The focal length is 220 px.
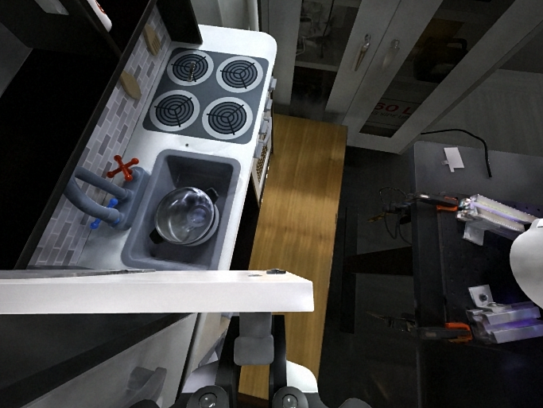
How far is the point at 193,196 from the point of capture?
51.4 cm

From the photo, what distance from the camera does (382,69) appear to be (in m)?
0.863

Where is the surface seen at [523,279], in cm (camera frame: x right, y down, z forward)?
(42.9, 12.8, 36.9)

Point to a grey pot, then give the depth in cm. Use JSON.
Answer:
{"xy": [168, 217], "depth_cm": 49.9}

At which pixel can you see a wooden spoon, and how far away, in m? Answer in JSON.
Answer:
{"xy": [127, 85], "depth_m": 0.445}

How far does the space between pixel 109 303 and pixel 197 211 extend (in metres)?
0.461

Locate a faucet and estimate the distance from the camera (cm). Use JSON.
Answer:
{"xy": [105, 215], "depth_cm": 31.2}

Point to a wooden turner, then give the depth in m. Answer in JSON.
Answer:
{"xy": [148, 33], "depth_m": 0.476}

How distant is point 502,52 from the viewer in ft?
2.471

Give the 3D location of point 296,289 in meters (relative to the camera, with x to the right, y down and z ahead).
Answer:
(0.008, 0.027, 0.068)

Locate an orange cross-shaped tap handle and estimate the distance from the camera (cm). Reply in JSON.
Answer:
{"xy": [133, 161], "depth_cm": 40.5}

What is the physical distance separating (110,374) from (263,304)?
6.20 inches

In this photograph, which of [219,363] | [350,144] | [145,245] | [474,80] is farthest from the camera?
[350,144]

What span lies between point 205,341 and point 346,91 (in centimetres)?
112.3

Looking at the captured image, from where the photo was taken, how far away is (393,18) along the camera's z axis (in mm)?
718

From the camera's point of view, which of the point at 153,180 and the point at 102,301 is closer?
the point at 102,301

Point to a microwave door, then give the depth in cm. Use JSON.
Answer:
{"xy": [268, 297], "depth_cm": 6.7}

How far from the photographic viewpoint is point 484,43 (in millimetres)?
736

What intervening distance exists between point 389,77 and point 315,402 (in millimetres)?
1156

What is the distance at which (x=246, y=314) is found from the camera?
90 mm

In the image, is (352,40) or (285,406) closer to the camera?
(285,406)

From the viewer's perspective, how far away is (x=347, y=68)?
3.019 feet

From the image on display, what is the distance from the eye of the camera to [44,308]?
66 millimetres
